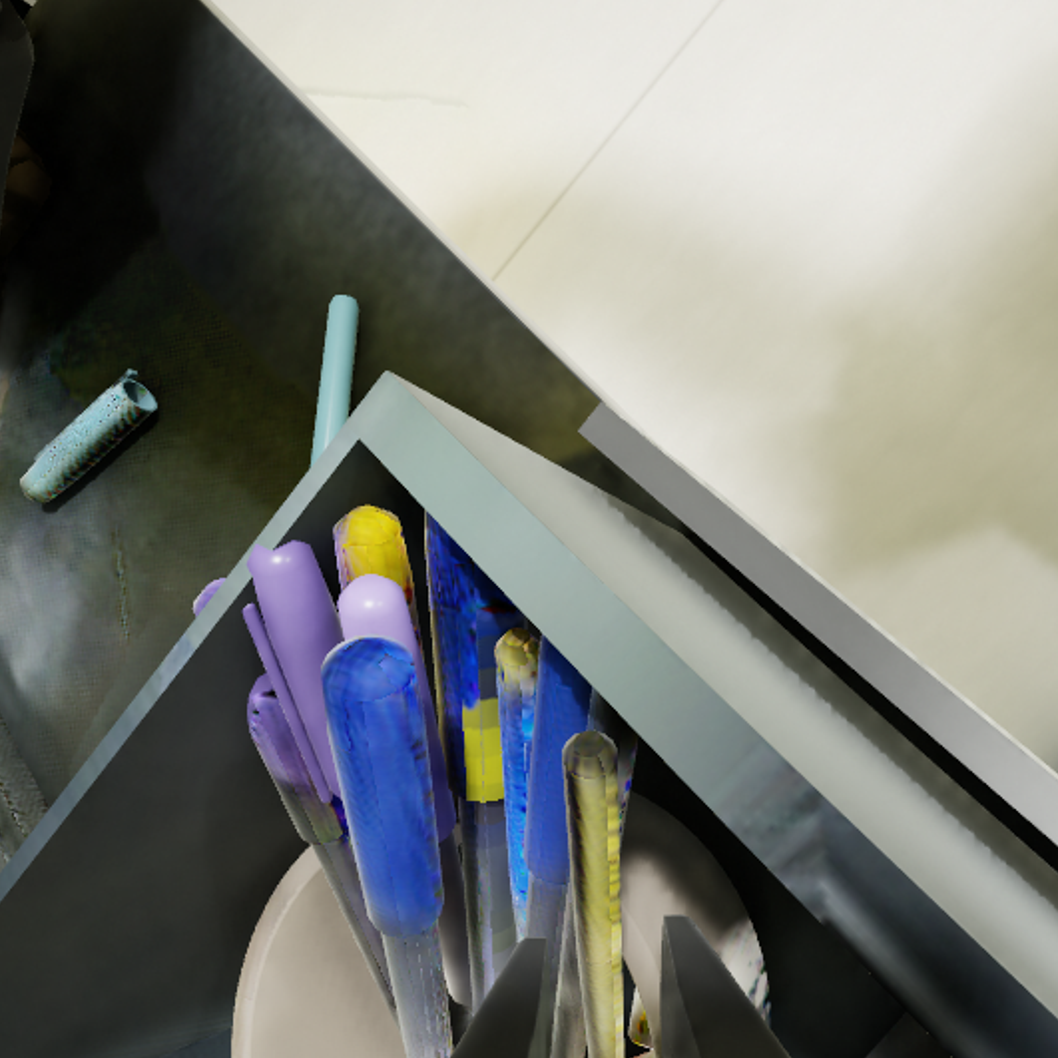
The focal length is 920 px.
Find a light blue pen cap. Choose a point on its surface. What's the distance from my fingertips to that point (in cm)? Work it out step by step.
Where the fingertips would meet: at (604, 966), depth ≈ 10.9 cm
Light blue pen cap: at (76, 437), depth ≈ 26.8 cm
Forward = object depth - fingertip depth = 26.8 - 10.9 = 15.9 cm
Right of the fingertips ≈ -15.4 cm
Down from the fingertips ≈ -8.5 cm
Total distance = sqrt(forward^2 + right^2 + down^2) = sqrt(15.9^2 + (-15.4)^2 + (-8.5)^2) = 23.7 cm
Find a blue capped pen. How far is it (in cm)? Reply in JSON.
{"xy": [387, 795], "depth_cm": 10.1}
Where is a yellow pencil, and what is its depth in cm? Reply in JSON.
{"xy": [600, 913], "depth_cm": 11.8}
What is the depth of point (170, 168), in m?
0.287
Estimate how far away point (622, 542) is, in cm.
12.5
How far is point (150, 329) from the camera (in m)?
0.280
